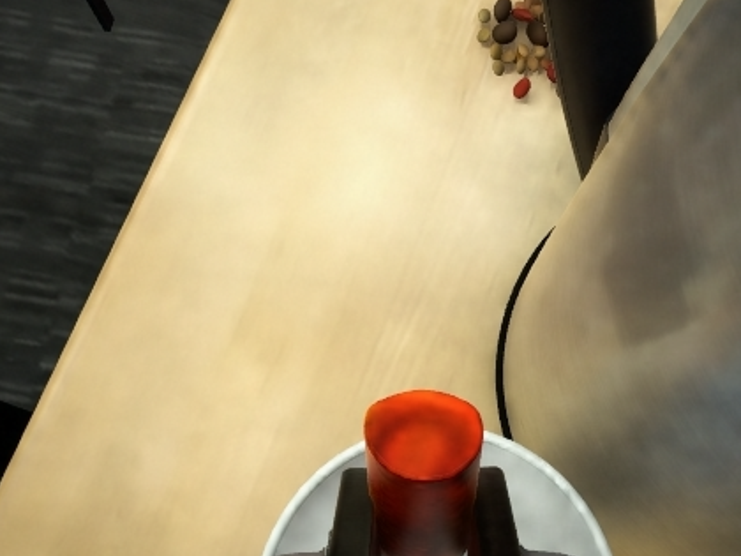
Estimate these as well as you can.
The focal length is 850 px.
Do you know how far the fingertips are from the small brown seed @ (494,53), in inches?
7.9 in
